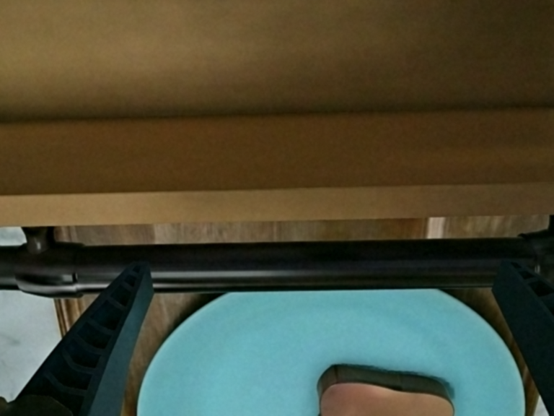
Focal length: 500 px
The estimated depth of point (472, 115) from the camera is 9 inches.
The distance from the camera to point (419, 50) is 9 inches.
From where the picture was taken, point (549, 127) is about 9 inches away.
